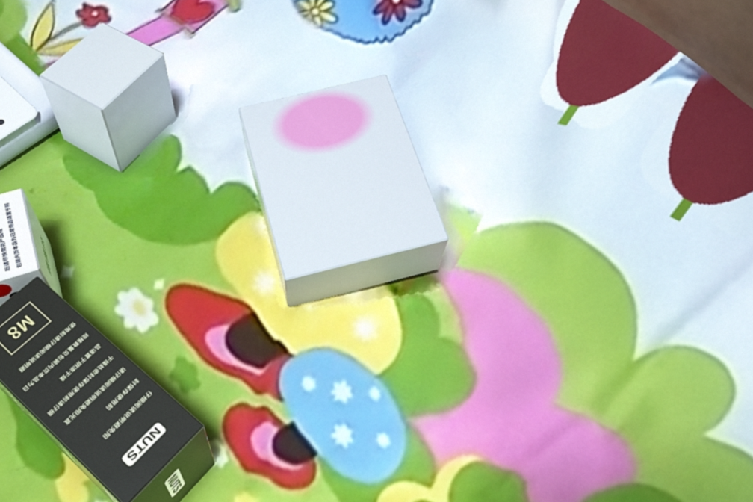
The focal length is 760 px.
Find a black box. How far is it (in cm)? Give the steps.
Pixel: (61, 356)
Opposite edges: (0, 305), (187, 492)
Size in pixels = √((187 - 0)² + (492 - 305)²) = 264 px
Physical size ≈ 9.1 cm
Depth = focal length · physical size / size in pixels = 760 · 9.1 / 264 = 26.2 cm
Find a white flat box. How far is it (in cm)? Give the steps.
Pixel: (382, 206)
Opposite edges: (319, 89), (371, 286)
Size in pixels = √((371 - 319)² + (286 - 89)²) = 204 px
Physical size ≈ 8.4 cm
Depth = focal length · physical size / size in pixels = 760 · 8.4 / 204 = 31.3 cm
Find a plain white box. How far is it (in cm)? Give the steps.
Pixel: (110, 112)
Opposite edges: (69, 50), (154, 138)
Size in pixels = √((154 - 69)² + (138 - 50)²) = 122 px
Physical size ≈ 5.3 cm
Depth = focal length · physical size / size in pixels = 760 · 5.3 / 122 = 33.0 cm
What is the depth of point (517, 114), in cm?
32.5
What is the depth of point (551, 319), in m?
0.301
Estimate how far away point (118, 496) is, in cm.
22.7
